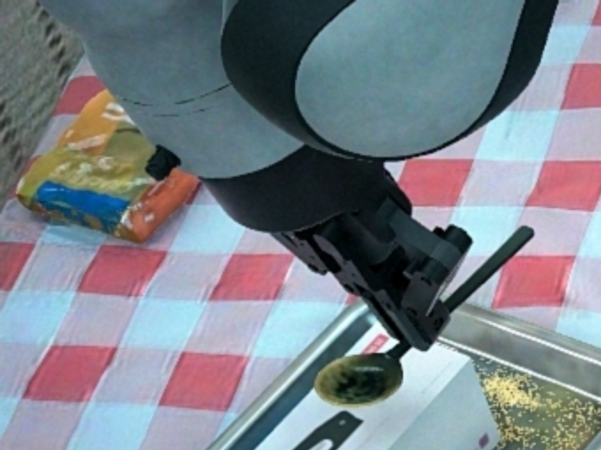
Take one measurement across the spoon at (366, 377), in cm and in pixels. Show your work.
Physical span ≈ 3.9 cm
Endpoints: (317, 393), (402, 367)
Apparent span = √((402 - 317)² + (393 - 367)²) = 89 px
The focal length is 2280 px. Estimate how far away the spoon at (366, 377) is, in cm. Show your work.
Distance from the camera = focal length · physical span / apparent span = 2280 · 3.9 / 89 = 99.9 cm
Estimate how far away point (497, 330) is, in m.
1.141
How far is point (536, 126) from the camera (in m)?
1.277
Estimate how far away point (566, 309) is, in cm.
116.0
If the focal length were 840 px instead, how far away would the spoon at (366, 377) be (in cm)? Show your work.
Distance from the camera = focal length · physical span / apparent span = 840 · 3.9 / 89 = 36.8 cm
